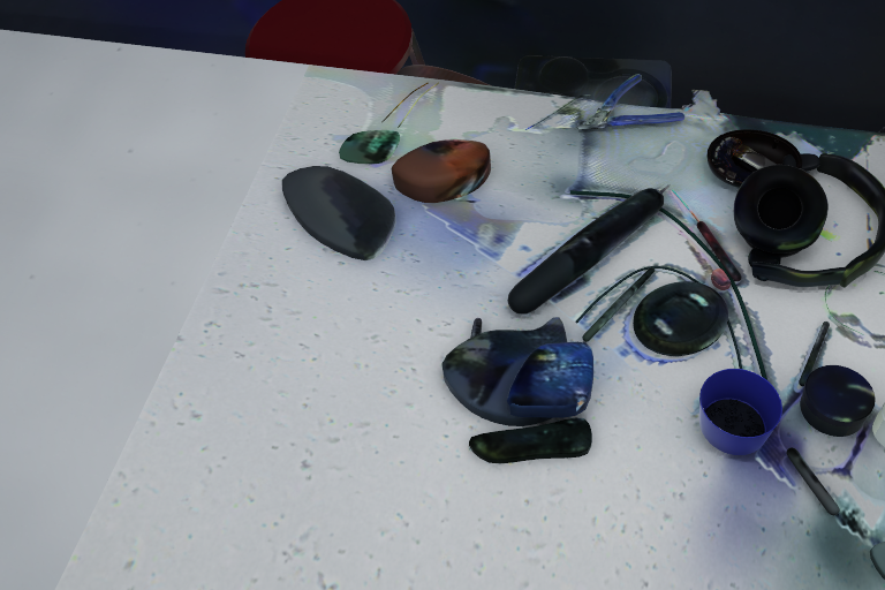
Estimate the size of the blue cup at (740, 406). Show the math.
Actual span ≈ 7.3 cm
Endpoints: (740, 369), (740, 454)
Span in pixels = 454 − 369 = 85 px
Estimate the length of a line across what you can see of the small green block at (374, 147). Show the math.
Actual span ≈ 6.6 cm
Endpoints: (341, 147), (397, 147)
Span in pixels = 397 − 341 = 56 px
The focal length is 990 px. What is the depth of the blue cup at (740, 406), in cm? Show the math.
Depth = focal length × actual span / span in pixels = 990 × 7.3 / 85 = 85.0 cm
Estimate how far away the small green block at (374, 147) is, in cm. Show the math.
Depth = focal length × actual span / span in pixels = 990 × 6.6 / 56 = 116.7 cm
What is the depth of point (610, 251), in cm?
100.0
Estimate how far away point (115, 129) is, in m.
1.258
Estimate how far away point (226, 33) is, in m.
2.515
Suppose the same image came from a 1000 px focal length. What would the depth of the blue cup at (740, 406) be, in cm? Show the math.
Depth = focal length × actual span / span in pixels = 1000 × 7.3 / 85 = 85.9 cm
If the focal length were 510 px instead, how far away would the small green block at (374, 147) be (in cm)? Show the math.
Depth = focal length × actual span / span in pixels = 510 × 6.6 / 56 = 60.1 cm
